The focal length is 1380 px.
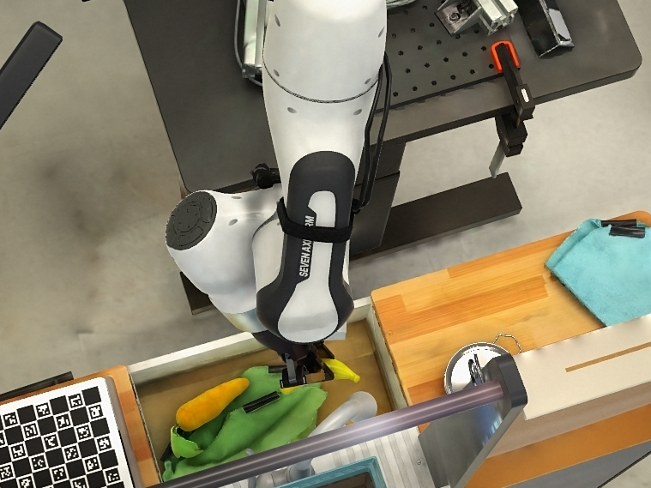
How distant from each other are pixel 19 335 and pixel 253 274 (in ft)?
3.152

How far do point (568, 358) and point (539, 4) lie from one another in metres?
0.613

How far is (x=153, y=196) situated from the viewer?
7.938 feet

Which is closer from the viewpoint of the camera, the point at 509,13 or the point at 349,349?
the point at 509,13

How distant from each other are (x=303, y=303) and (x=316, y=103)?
0.230 m

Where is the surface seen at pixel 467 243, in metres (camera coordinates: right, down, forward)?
(0.248, -0.002, 2.424)

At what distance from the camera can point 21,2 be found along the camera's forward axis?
253.0 cm

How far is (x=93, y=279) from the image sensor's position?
2364 millimetres

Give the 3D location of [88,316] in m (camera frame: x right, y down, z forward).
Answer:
(-0.402, 0.122, 2.342)

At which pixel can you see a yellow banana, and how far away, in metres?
(346,373), 1.704 metres

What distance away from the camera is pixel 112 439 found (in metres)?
1.661

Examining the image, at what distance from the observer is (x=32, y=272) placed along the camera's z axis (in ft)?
7.749

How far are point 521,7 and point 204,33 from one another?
1.323ft

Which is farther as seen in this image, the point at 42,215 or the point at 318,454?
the point at 42,215

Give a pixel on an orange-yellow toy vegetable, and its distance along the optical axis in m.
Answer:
[207,406], 1.766 m

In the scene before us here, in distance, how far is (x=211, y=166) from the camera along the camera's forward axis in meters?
1.667

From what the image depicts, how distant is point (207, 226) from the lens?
1419 millimetres

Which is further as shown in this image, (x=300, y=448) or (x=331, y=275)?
(x=331, y=275)

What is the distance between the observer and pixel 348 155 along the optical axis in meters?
1.275
